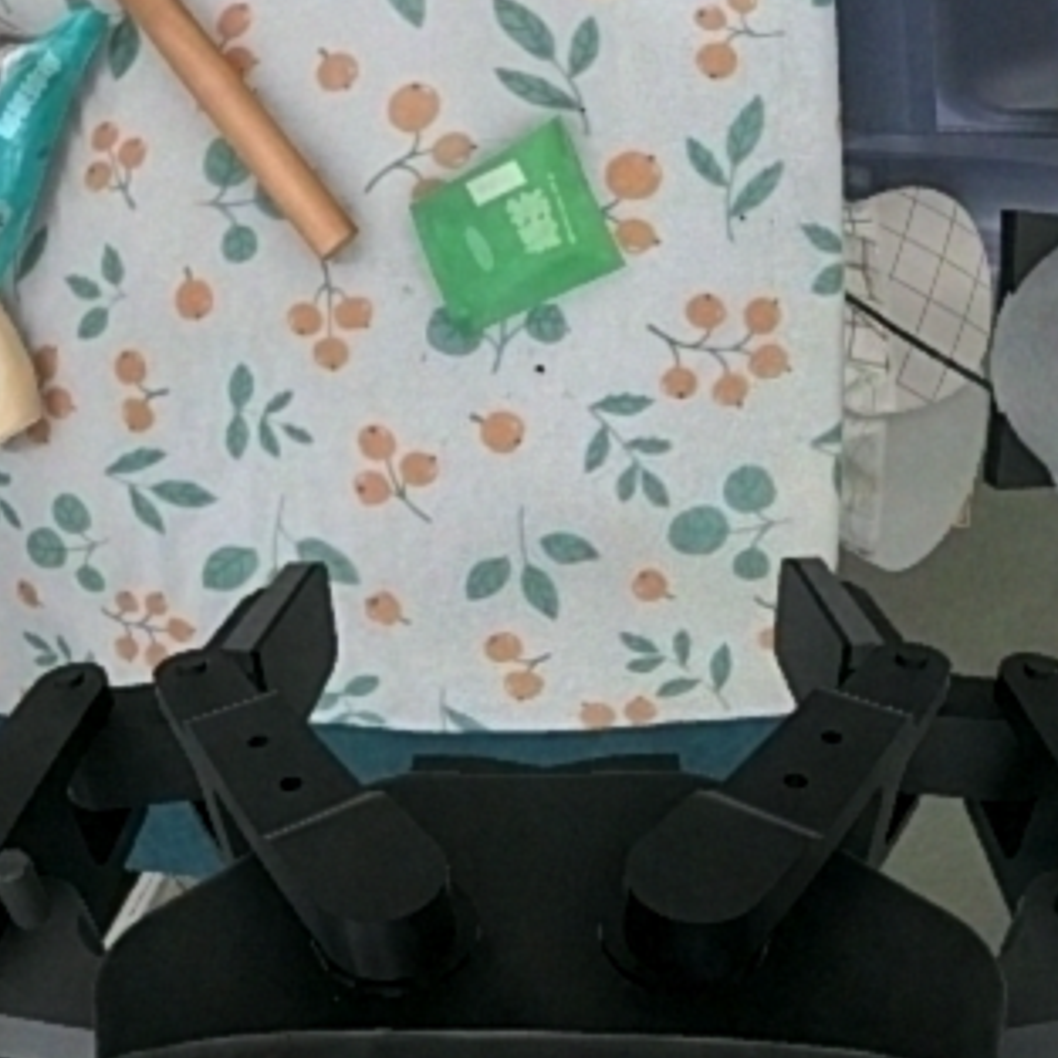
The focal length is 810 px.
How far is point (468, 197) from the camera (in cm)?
39.7
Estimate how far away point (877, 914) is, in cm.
6.3
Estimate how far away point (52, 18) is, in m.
0.356
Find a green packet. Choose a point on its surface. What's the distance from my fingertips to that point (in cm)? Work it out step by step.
Where the fingertips would meet: at (553, 594), depth ≈ 15.5 cm
Green packet: at (488, 275), depth ≈ 41.3 cm
Ahead = object depth - fingertip depth = 41.3 - 15.5 = 25.8 cm
Right of the fingertips ≈ -4.7 cm
Down from the fingertips ≈ -13.0 cm
Total distance = √(ahead² + right² + down²) = √(25.8² + (-4.7)² + (-13.0)²) = 29.3 cm
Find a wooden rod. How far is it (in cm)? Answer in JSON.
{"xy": [258, 126], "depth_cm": 36.8}
